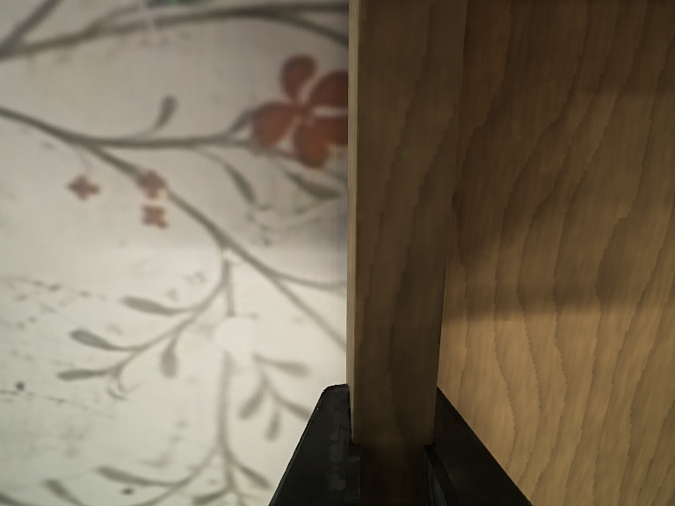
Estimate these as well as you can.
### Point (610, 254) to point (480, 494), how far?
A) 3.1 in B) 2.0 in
B

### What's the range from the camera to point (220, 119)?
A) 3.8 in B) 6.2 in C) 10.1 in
A

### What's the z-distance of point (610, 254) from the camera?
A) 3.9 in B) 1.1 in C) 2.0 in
A

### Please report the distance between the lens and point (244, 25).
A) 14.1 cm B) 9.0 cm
B

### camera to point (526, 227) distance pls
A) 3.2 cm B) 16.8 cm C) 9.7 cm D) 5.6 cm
C

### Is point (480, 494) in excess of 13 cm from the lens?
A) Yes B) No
B

